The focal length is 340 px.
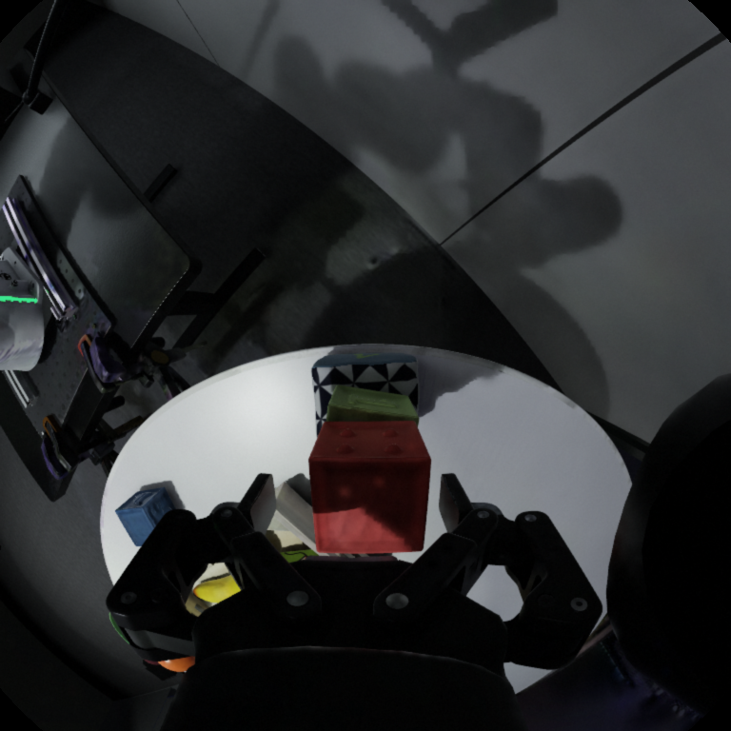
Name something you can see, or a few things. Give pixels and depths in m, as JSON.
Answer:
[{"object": "red cube", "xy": [374, 507], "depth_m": 0.146}, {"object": "patterned cube", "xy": [362, 373], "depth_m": 0.241}, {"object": "light green cube", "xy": [340, 407], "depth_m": 0.191}]

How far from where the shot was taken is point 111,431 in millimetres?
512

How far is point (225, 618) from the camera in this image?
66 millimetres

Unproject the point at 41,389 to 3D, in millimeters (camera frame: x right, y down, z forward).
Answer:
(-562, 42, 389)

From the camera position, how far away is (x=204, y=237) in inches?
51.27

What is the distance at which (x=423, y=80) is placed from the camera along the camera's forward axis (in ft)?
1.63

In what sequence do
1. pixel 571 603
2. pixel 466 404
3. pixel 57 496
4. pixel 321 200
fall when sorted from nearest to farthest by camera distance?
pixel 571 603
pixel 466 404
pixel 57 496
pixel 321 200

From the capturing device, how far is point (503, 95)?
39.4cm

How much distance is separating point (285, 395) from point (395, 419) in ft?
0.54

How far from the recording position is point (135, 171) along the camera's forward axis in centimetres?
123.2

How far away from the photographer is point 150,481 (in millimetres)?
346

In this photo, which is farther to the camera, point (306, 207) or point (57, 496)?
point (306, 207)

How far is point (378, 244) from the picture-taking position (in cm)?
131.8

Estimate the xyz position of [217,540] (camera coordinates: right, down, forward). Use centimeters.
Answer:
(-5.7, 6.7, 10.9)

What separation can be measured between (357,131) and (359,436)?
1.13 m

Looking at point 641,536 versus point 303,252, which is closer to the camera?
point 641,536

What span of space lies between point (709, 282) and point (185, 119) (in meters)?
2.01

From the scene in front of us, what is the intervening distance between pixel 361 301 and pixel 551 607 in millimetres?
1335
